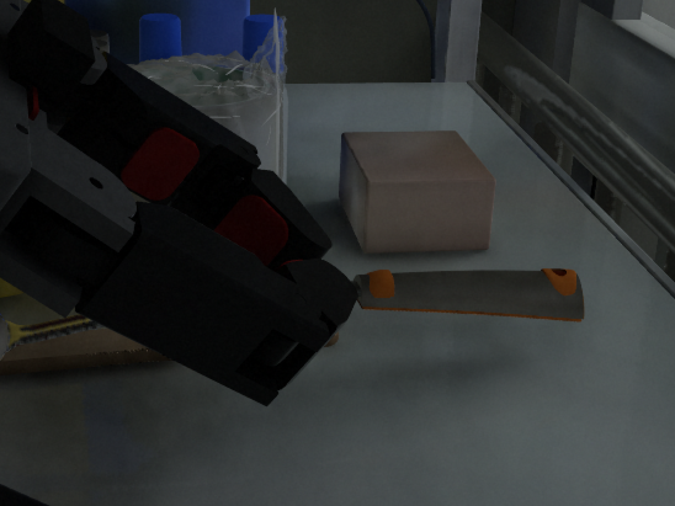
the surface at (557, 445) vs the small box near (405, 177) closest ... the surface at (557, 445)
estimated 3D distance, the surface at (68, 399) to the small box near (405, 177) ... 25 cm
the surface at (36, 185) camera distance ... 38 cm
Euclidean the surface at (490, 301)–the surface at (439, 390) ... 5 cm
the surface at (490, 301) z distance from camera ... 55 cm
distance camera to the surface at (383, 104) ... 96 cm
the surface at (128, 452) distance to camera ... 48 cm
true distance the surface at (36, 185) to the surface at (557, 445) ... 25 cm
